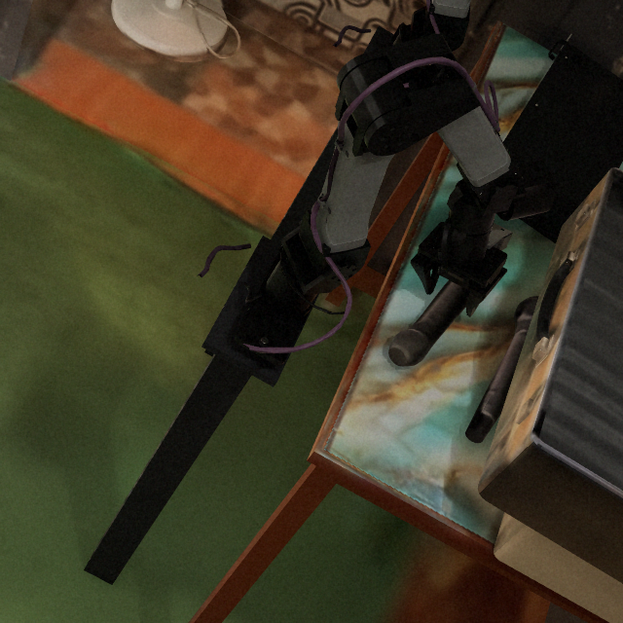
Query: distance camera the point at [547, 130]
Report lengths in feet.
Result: 7 ft
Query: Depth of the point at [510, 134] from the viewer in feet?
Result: 7 ft
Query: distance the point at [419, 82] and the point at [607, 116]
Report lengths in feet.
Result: 3 ft
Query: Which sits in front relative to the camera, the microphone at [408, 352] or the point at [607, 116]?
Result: the microphone at [408, 352]
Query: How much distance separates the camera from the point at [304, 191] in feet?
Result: 7 ft
